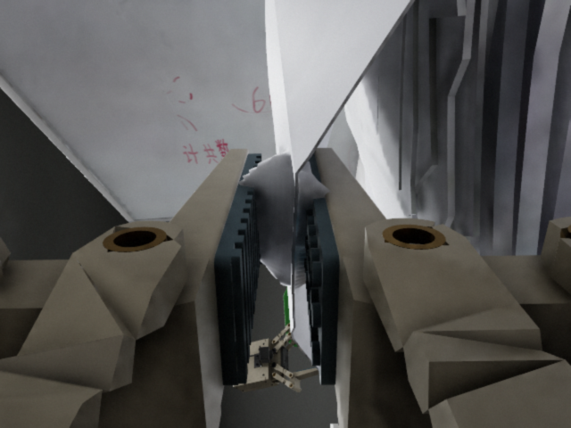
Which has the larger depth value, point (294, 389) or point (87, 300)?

Point (294, 389)

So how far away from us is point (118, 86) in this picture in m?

0.647m

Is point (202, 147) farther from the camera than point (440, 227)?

Yep

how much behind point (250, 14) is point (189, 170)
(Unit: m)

0.324m

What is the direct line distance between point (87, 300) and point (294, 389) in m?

0.870m

